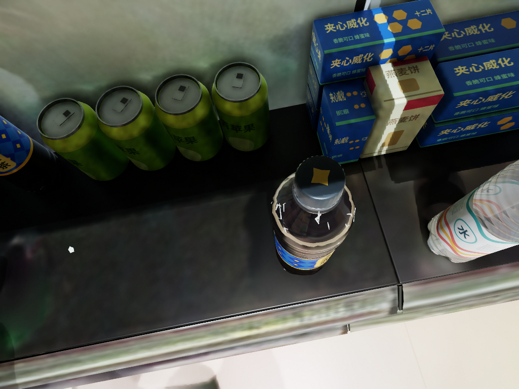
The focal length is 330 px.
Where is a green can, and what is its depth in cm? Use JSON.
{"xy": [247, 84], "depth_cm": 37.7}
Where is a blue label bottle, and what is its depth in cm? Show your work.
Location: (26, 171)
Edges: (6, 180), (34, 140)
Span in the image = sqrt((34 - 6)**2 + (180 - 140)**2) = 49 px
Real span ~ 6.0 cm
Distance = focal length * real span / span in the image = 330 * 6.0 / 49 = 40.4 cm
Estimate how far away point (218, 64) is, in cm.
39.4
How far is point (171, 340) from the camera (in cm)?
40.1
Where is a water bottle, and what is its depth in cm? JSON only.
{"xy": [488, 227], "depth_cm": 28.8}
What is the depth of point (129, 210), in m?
0.455
